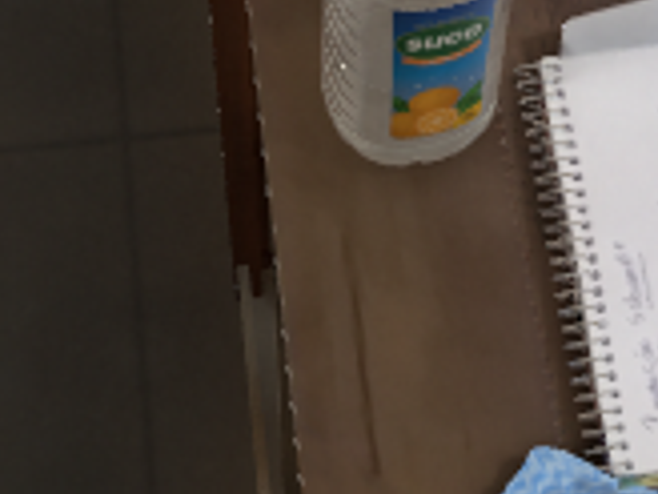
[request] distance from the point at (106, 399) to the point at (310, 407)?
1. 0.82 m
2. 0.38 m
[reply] 1.
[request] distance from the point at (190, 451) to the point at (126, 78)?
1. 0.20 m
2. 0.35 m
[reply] 2.
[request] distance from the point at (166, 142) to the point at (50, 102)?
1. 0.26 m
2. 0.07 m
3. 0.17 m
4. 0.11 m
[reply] 4.
